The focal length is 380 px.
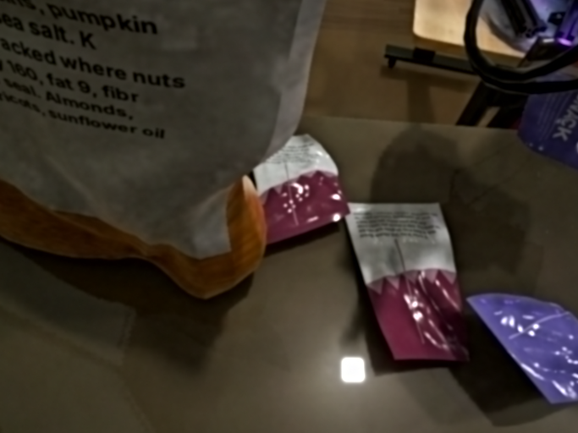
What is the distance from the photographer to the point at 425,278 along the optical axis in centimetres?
23.8

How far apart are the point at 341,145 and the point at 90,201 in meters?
0.205

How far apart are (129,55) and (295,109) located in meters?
0.044

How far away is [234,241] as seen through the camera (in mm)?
181

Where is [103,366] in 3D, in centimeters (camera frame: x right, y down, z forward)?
(-10.7, 8.7, 22.2)

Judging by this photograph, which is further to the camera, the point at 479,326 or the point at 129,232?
the point at 479,326

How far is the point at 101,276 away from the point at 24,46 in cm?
18.0

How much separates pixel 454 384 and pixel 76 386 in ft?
0.711

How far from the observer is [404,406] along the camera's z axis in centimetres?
21.5

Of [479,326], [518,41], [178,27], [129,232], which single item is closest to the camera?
[178,27]

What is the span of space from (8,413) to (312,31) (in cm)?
24.8

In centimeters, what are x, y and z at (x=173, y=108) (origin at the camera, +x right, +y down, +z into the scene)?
(-3.1, -2.9, 10.1)

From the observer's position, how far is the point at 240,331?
0.234m

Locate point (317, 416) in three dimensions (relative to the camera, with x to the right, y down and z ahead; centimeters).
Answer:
(1.6, 11.1, 21.1)

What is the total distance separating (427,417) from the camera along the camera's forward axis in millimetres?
212

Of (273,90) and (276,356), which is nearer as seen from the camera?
(273,90)

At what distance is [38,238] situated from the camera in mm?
222

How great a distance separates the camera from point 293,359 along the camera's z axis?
0.226 m

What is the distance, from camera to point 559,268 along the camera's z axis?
0.861 feet

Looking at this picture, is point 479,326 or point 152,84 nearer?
point 152,84

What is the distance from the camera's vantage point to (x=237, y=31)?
82mm

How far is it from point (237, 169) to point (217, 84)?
0.030 metres

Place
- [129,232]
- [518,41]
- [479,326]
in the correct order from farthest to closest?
[518,41] > [479,326] > [129,232]
